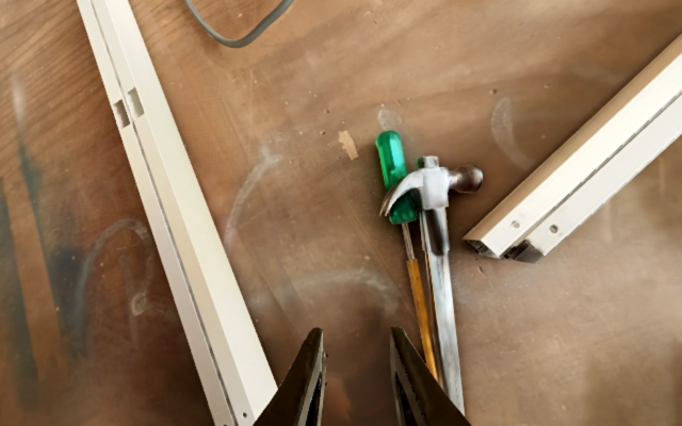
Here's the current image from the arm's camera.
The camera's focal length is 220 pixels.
What's the z-distance of the point at 84,288 from the camera, in centimetres? Answer in a sentence. Answer: The camera sees the point at 84,288 at a depth of 29.1 centimetres.
Where along the depth axis is the long white profile near 546,229, counting from the camera, in centimetres? Answer in a sentence. Answer: The camera sees the long white profile near 546,229 at a depth of 16.8 centimetres.
depth from camera for the white metal profile near 595,138
Measure in centimetres. Answer in a sentence. Answer: The white metal profile near 595,138 appears at a camera distance of 16.9 centimetres.
I need to know: is the green screwdriver near 404,210 over 50 centimetres from the camera? True or false? Answer: false
Can you tell how far the point at 185,92 is from the camera, in centimetres? Answer in a sentence. Answer: The depth of the point at 185,92 is 29.8 centimetres.
